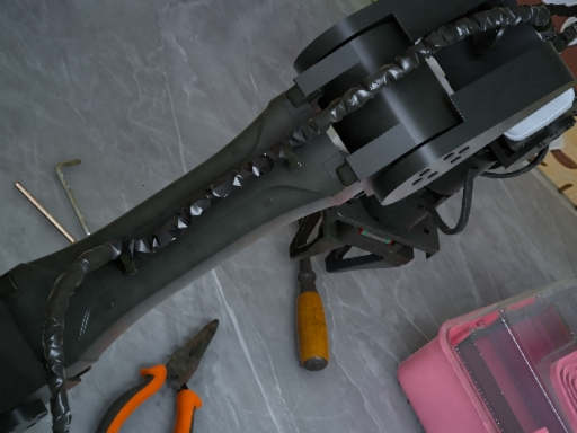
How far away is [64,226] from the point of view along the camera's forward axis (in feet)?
3.47

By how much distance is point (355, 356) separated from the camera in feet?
3.84

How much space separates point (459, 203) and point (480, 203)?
31 mm

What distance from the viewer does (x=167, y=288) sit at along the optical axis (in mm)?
775

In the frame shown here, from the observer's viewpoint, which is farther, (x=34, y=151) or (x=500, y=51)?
(x=34, y=151)

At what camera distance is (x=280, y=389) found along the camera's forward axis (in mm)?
1103

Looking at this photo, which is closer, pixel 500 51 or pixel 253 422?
pixel 500 51

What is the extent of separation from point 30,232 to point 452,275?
0.42 meters

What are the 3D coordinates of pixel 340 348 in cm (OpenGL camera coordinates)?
(4.2, -10.7, -116.4)

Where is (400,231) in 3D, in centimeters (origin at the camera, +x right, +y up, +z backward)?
(8.5, -1.2, -109.9)

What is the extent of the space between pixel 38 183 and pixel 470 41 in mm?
392

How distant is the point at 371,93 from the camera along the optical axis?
2.428ft

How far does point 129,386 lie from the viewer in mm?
1018

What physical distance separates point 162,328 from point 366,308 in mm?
214

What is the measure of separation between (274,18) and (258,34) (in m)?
0.03

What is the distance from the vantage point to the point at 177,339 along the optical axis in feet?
3.50

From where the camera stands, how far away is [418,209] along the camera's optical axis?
107.1 centimetres

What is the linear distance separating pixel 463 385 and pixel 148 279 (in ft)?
1.40

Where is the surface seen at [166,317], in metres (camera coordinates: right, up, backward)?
(-0.091, -0.075, -1.071)

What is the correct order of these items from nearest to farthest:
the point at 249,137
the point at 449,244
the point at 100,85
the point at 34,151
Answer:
the point at 249,137 < the point at 34,151 < the point at 100,85 < the point at 449,244

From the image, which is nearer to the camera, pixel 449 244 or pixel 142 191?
pixel 142 191

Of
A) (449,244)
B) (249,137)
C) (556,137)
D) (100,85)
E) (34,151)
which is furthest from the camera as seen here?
(449,244)

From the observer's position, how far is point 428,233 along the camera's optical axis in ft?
3.67
